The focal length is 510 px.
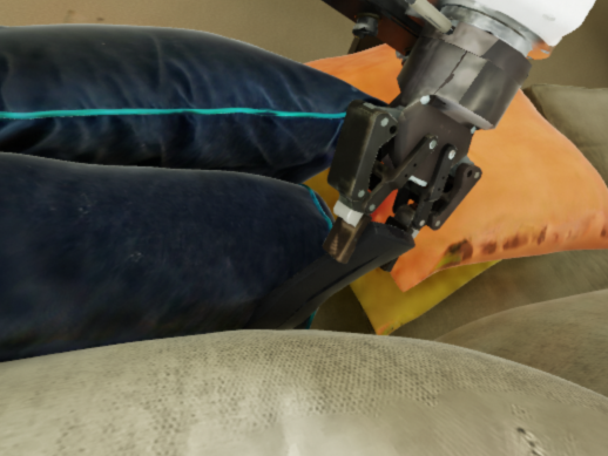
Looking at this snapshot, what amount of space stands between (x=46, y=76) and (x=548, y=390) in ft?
1.29

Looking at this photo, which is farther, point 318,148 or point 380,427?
point 318,148

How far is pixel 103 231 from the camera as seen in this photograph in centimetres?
34.0

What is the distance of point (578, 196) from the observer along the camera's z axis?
0.65m

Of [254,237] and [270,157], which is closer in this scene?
[254,237]

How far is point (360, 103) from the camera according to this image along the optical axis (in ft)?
1.03

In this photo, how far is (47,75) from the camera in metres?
0.38

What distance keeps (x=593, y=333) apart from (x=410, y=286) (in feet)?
0.58

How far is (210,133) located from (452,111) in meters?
0.20

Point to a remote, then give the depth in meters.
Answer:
[366,252], 0.360 meters

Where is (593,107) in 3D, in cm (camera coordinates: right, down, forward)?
(65.6, -27.5, 117.1)

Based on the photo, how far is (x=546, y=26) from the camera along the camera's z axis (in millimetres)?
274

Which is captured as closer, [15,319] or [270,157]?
[15,319]

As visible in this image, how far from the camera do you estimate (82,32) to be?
0.42m

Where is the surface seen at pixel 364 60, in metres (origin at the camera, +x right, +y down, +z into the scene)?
(0.085, -0.237, 0.716)

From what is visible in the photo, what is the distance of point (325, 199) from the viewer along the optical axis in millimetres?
695

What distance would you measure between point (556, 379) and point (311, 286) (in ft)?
0.56

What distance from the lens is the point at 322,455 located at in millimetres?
223
